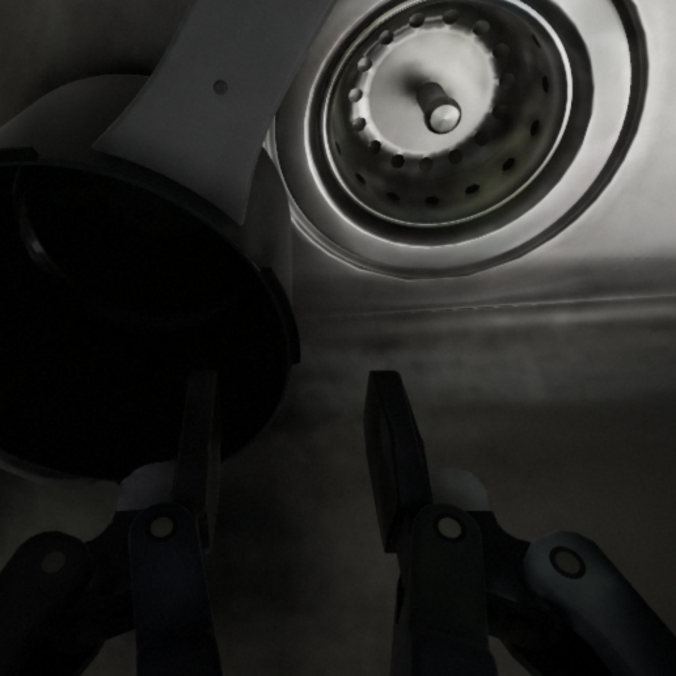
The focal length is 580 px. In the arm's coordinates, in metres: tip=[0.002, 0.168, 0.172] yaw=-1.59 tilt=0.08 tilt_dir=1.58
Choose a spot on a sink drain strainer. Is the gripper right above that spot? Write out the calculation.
Sink drain strainer: pixel (435, 91)
Where the gripper would land: (300, 222)
Gap right in the image: about 0.045 m
Gap up in the image: about 0.042 m
Image right, in the arm's axes = (cos(yaw), sin(yaw)) = (cos(-1.59), sin(-1.59)) = (-0.019, -1.000)
Image up, in the arm's axes = (-sin(yaw), cos(yaw)) = (1.000, -0.019)
Move = gap right * image right + gap up * image up = 0.045 * (-0.019, -1.000) + 0.042 * (1.000, -0.019) = (0.041, -0.046) m
New position = tip + move = (0.002, 0.168) + (0.041, -0.046) = (0.043, 0.122) m
Length of the move = sqrt(0.041^2 + (-0.046)^2) = 0.062 m
Lined up (within 0.02 m)? 0.062 >= 0.02, so no
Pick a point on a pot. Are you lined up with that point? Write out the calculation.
Pot: pixel (55, 371)
Where the gripper would land: (300, 222)
Gap right in the image: about -0.087 m
Gap up in the image: about -0.043 m
Image right, in the arm's axes = (cos(yaw), sin(yaw)) = (cos(-1.59), sin(-1.59)) = (-0.019, -1.000)
Image up, in the arm's axes = (-sin(yaw), cos(yaw)) = (1.000, -0.019)
Move = gap right * image right + gap up * image up = -0.087 * (-0.019, -1.000) + (-0.043) * (1.000, -0.019) = (-0.041, 0.088) m
New position = tip + move = (0.002, 0.168) + (-0.041, 0.088) = (-0.039, 0.256) m
Length of the move = sqrt((-0.041)^2 + 0.088^2) = 0.097 m
Lined up (within 0.02 m)? 0.097 >= 0.02, so no
